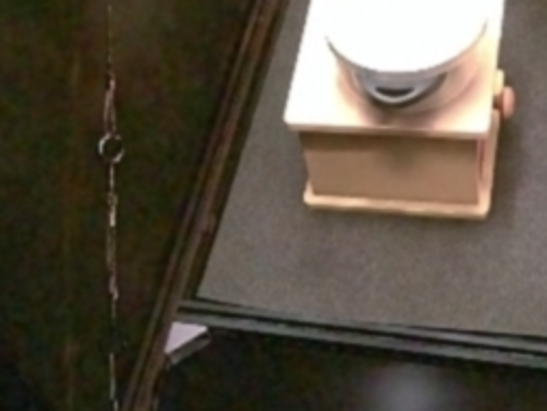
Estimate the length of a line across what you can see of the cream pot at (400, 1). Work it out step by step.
Real size ~ 11.5 cm
Edge pixels: (334, 55), (488, 4)
Apparent size = sqrt((488 - 334)**2 + (55 - 4)**2) = 162 px
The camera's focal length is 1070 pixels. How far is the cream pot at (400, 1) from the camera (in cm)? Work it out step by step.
Distance = focal length * real size / apparent size = 1070 * 11.5 / 162 = 76.0 cm
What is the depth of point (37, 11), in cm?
60.5
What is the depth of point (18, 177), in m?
0.607
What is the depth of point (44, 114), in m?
0.627
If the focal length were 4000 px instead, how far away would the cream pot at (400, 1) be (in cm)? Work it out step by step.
Distance = focal length * real size / apparent size = 4000 * 11.5 / 162 = 284.0 cm
